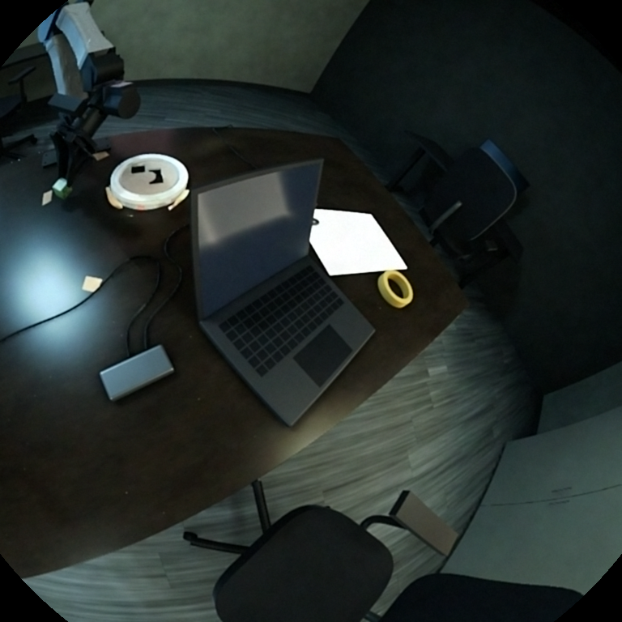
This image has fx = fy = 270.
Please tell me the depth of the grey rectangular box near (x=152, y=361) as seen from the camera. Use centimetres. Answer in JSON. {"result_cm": 34.5}
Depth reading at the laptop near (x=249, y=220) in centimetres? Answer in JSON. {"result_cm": 39.4}
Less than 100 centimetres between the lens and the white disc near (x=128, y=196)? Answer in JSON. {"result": true}
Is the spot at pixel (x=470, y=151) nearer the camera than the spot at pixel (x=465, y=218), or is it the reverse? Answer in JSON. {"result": "spot at pixel (x=470, y=151)"}
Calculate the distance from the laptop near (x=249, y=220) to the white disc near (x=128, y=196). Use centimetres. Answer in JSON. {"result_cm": 29.5}
